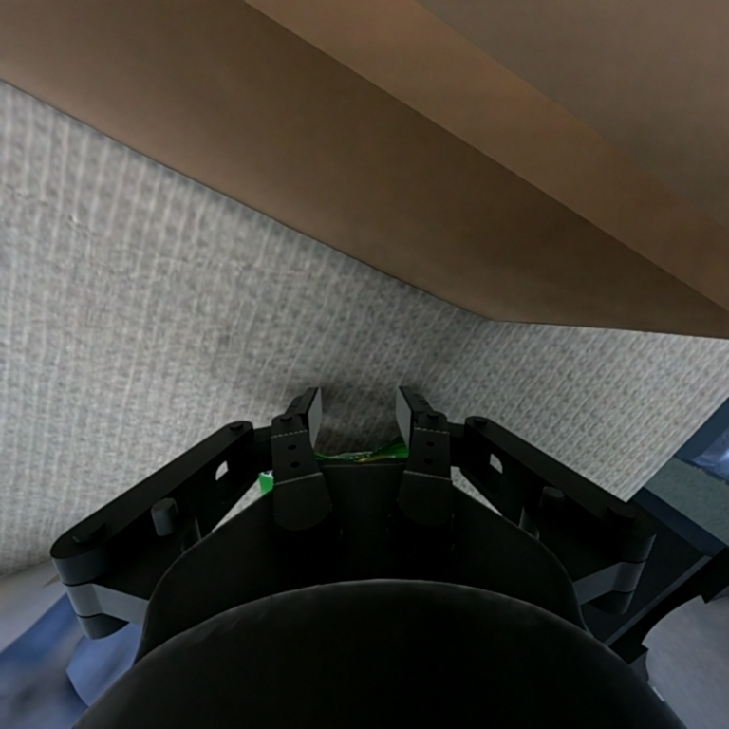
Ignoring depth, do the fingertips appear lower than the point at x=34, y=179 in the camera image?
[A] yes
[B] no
[A] yes

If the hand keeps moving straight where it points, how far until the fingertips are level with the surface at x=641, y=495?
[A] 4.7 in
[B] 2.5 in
[A] 4.7 in

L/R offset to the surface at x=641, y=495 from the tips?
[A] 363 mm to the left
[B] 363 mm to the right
[B] 363 mm to the right

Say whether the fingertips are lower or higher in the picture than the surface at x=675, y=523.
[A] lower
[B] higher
[B] higher

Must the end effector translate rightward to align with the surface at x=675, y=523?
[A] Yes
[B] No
[A] Yes

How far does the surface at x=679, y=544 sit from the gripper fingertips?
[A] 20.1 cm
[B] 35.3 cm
[B] 35.3 cm

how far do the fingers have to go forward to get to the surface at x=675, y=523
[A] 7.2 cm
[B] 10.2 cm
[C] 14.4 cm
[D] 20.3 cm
[A] 7.2 cm

